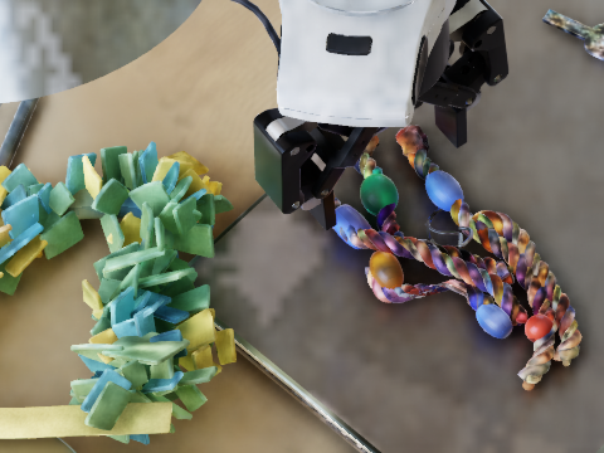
Q1. What's the spatial distance between the patterned key seen at (602, 38) and the pen seen at (8, 144)?
[a] 56 cm
[b] 35 cm
A1. b

Q2. Depth to the patterned key seen at (602, 38), please.
[a] 1347 cm
[b] 283 cm
[c] 617 cm
[d] 129 cm
A2. d

Q3. What's the as-the-crow-flies distance from pixel (409, 302) to pixel (524, 195)?
[a] 15 cm
[b] 23 cm
[c] 6 cm
[d] 9 cm
A3. d

Q4. I want to know how far the pen seen at (8, 144) is from the camera.
[a] 130 cm
[b] 221 cm
A4. a

Q5. Say the depth of pixel (592, 208).
[a] 61 cm
[b] 505 cm
[c] 124 cm
[d] 250 cm
A5. c

